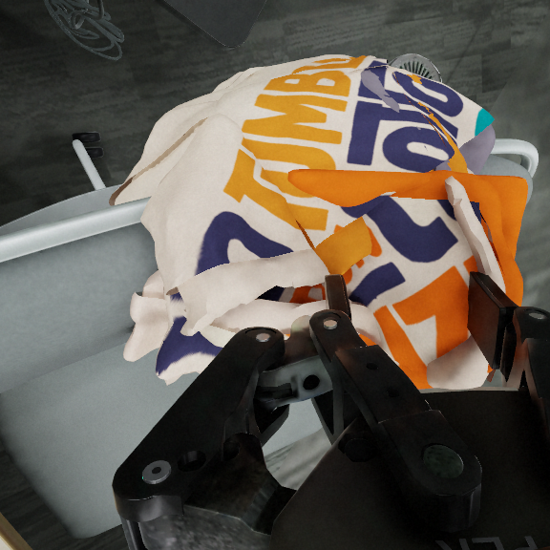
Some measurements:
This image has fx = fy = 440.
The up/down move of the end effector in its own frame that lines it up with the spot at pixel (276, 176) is 0.043 metres up.
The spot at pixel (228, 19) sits 0.413 metres from the camera.
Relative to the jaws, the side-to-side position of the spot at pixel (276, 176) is 0.049 metres to the left.
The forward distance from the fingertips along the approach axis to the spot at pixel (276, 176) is 0.021 metres.
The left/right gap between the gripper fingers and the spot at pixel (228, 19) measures 0.110 metres to the left.
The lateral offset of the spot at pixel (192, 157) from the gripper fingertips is 0.079 metres to the left.
